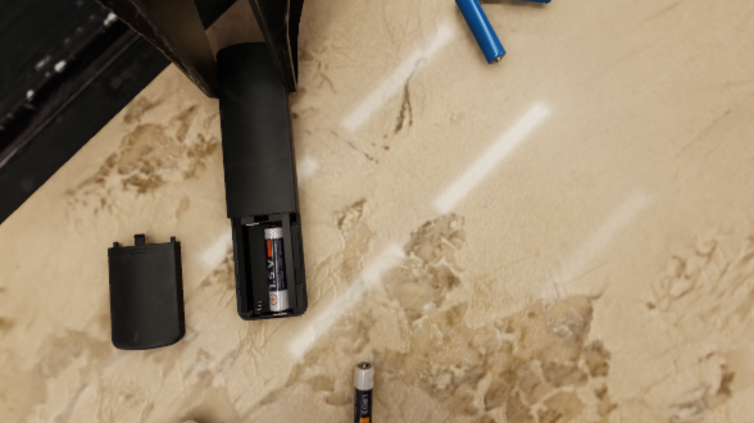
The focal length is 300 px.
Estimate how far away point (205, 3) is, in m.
0.194
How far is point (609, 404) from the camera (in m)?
0.165
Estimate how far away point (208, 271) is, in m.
0.172
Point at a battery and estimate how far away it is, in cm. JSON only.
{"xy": [359, 383], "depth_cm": 15.7}
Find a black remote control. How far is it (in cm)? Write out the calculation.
Location: (248, 107)
Edges: (249, 42), (272, 318)
Size in the image = √((272 - 249)² + (318 - 42)²) = 277 px
Physical size ≈ 15.2 cm
Distance = focal length · physical size / size in the image = 300 · 15.2 / 277 = 16.5 cm
